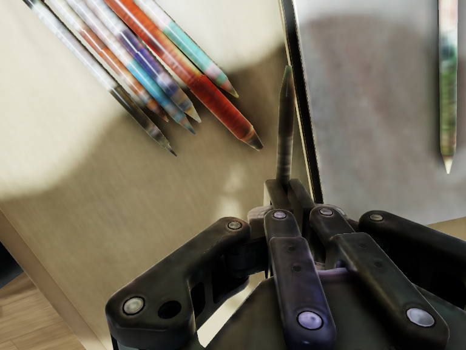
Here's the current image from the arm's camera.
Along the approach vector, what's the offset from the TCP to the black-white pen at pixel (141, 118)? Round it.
~2 in

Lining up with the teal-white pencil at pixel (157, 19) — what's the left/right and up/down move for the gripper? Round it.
Left by 3 in, up by 3 in

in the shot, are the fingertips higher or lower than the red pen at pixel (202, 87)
Lower

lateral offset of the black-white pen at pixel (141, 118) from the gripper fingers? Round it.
Left by 3 in

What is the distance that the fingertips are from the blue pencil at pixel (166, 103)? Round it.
~4 in

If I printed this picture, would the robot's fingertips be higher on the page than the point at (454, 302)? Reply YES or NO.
YES

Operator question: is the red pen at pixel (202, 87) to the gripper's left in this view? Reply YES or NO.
YES

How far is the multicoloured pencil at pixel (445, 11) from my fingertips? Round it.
~5 in

